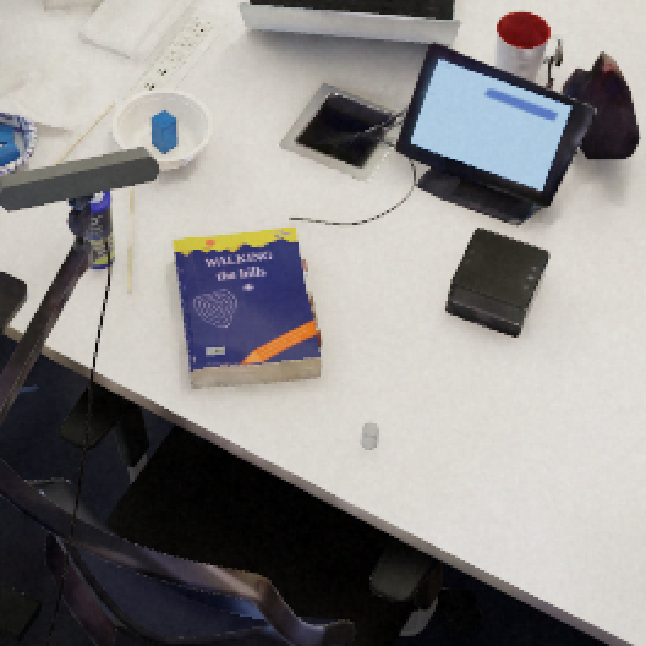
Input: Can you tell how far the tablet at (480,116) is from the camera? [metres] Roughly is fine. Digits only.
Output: 2.7
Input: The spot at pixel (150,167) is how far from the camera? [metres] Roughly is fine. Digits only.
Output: 1.9
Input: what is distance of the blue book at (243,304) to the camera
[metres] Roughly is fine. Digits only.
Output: 2.5
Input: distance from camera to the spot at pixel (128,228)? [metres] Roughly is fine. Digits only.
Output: 2.7
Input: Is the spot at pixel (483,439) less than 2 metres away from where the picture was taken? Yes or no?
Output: no
